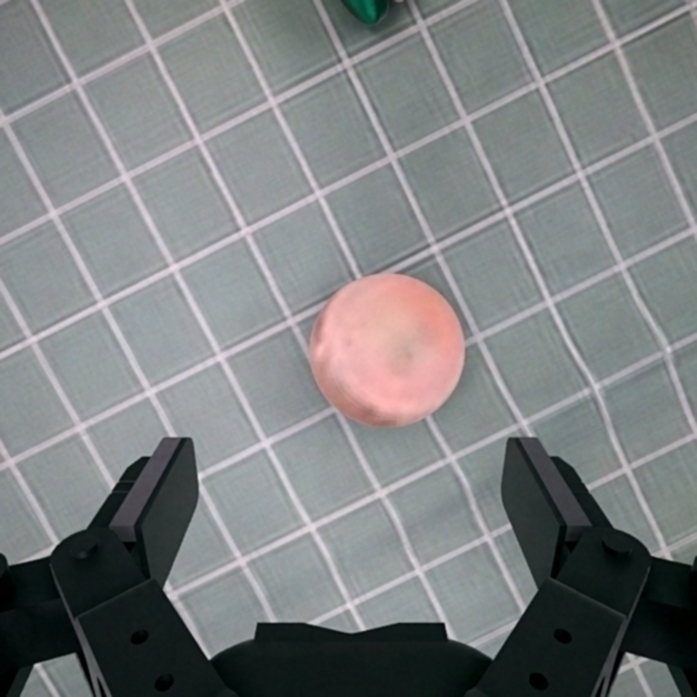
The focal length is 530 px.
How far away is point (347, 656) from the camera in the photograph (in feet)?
0.26

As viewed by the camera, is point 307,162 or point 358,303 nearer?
point 358,303

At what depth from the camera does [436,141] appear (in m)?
0.25

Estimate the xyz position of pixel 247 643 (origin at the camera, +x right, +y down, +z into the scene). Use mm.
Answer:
(-16, 47, 83)

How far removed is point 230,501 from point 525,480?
17.3 cm

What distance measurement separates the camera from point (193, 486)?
14.4cm

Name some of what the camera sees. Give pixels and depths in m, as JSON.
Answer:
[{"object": "pale pink ball", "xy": [361, 346], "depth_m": 0.194}]

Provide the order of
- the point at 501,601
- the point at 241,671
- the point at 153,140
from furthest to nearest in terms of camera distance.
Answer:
the point at 501,601, the point at 153,140, the point at 241,671

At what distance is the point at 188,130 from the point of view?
24.6 centimetres

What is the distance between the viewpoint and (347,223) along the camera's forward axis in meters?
0.25

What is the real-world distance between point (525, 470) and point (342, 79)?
7.85 inches

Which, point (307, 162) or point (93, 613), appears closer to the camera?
point (93, 613)

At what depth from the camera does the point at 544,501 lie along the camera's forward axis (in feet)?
0.38

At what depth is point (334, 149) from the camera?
0.814 ft

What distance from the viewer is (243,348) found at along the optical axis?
25.5 centimetres

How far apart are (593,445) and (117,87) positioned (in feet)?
0.93

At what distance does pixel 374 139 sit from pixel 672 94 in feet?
0.47

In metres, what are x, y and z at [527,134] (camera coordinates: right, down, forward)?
(0.084, -0.101, 0.249)
